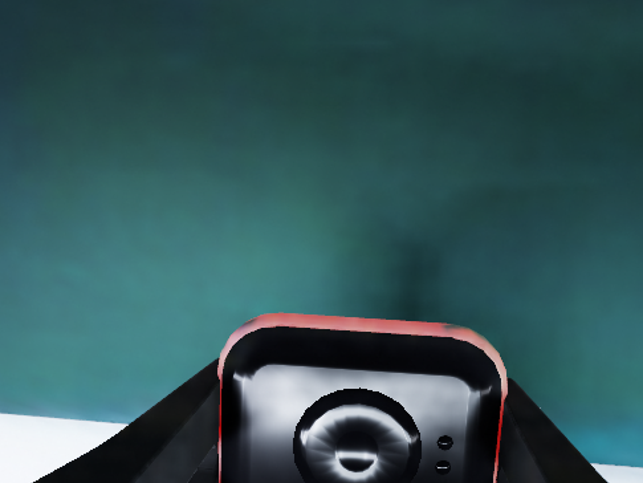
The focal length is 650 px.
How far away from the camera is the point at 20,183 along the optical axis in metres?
0.161

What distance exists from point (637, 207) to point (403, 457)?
0.068m

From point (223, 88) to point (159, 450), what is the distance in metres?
0.087

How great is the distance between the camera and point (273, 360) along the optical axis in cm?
9.6

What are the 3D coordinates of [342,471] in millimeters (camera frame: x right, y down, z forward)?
(3, 34, 97)

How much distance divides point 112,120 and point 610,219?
109 millimetres

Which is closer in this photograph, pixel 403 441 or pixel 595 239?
pixel 403 441

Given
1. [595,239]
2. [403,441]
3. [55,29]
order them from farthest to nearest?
[55,29] → [595,239] → [403,441]

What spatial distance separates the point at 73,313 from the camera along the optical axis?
16.4 centimetres

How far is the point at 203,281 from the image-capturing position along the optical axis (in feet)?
0.500

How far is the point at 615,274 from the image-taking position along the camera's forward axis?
126 millimetres

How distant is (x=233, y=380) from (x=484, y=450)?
0.127 feet

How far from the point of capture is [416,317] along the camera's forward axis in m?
0.140

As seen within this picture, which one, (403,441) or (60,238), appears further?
(60,238)

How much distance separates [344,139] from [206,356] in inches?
2.40

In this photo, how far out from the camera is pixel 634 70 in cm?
11.9

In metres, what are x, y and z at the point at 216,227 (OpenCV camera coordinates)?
(-0.023, -0.003, 0.149)

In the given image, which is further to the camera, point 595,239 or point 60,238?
point 60,238

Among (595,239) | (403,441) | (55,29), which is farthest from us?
(55,29)

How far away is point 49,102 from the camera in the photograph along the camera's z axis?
15.5 cm

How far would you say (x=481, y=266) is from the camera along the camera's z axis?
0.133 meters

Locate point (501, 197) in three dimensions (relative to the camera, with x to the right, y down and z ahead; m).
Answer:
(0.037, -0.009, 0.130)
